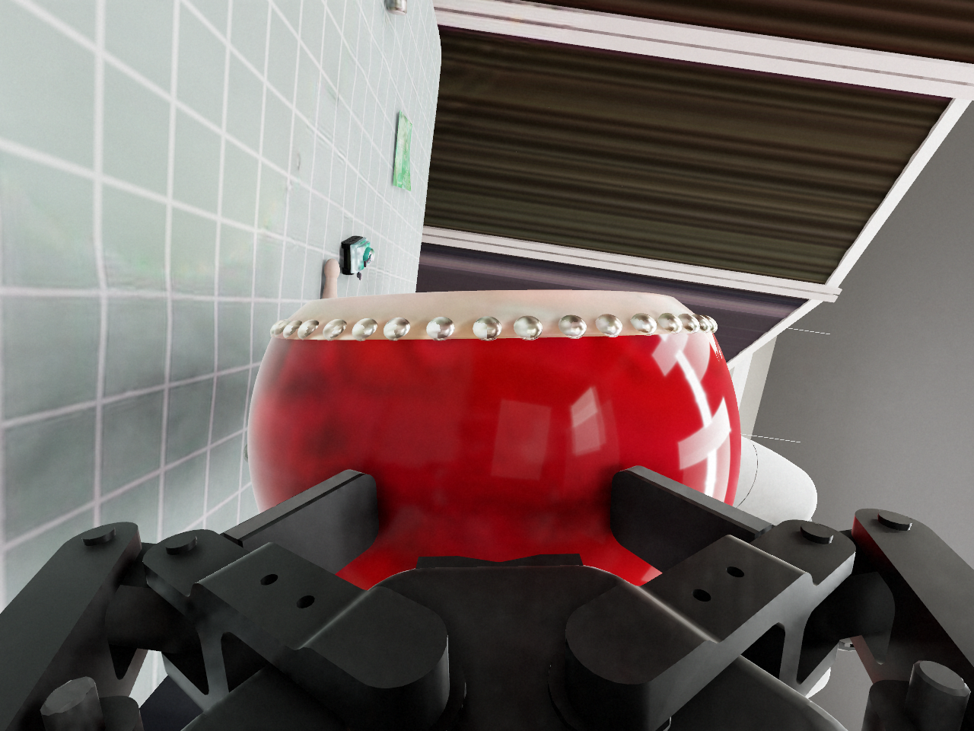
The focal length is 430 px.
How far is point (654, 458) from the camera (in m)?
0.126
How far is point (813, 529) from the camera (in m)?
0.083
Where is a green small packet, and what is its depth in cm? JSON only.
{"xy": [404, 143], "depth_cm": 60.3}
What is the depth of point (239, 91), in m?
0.249
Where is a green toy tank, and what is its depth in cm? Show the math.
Pixel: (355, 255)
Edges: (357, 236), (358, 277)
Span in pixels = sqrt((358 - 357)^2 + (277 - 236)^2) = 41 px
True span: about 4.4 cm
Depth = focal length * true span / span in pixels = 430 * 4.4 / 41 = 46.1 cm
